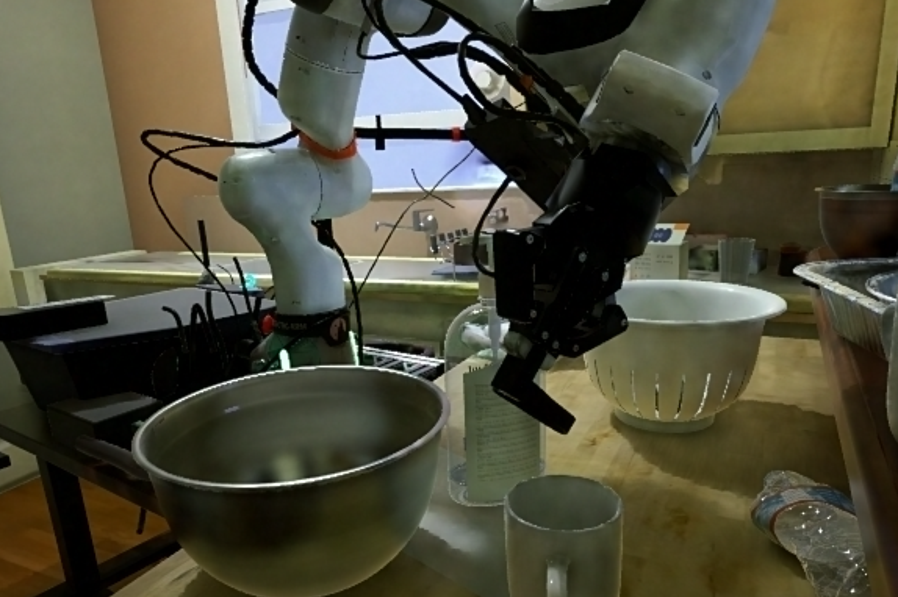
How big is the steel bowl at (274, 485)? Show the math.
True size: about 20.9 cm
Opposite edges: (161, 510), (439, 455)
Apparent size = sqrt((439 - 161)^2 + (510 - 455)^2) = 283 px
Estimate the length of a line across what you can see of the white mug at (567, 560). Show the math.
True size: about 7.8 cm
Opposite edges: (506, 560), (621, 560)
Apparent size = 621 - 506 = 115 px
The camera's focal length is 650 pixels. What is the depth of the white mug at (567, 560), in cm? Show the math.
Depth = focal length * true size / apparent size = 650 * 7.8 / 115 = 44.1 cm
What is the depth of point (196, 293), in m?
1.38
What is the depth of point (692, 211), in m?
2.06
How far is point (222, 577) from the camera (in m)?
0.49
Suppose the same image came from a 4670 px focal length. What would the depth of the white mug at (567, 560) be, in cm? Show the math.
Depth = focal length * true size / apparent size = 4670 * 7.8 / 115 = 316.7 cm
